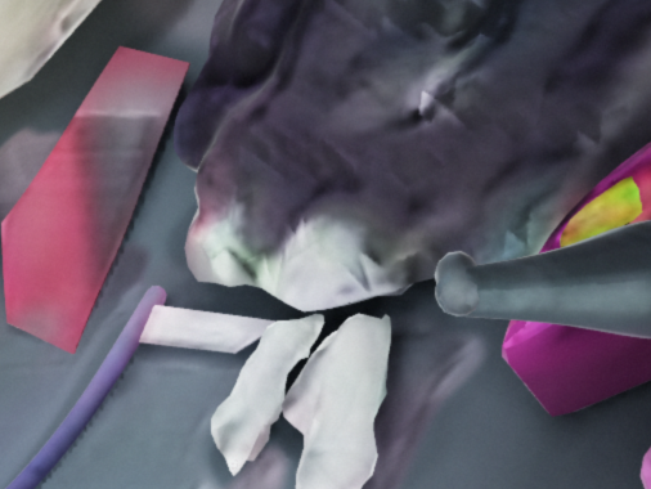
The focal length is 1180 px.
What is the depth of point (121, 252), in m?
0.33
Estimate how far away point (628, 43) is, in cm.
23.1
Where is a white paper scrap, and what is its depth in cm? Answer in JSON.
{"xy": [357, 367], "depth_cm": 25.3}
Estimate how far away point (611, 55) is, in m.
0.23
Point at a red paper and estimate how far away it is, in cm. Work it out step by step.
Position in the image: (48, 303)
Endpoints: (20, 329), (140, 50)
Apparent span = √((140 - 20)² + (329 - 50)²) = 304 px
Real span ≈ 9.2 cm
Depth = focal length · real span / apparent span = 1180 · 9.2 / 304 = 35.7 cm
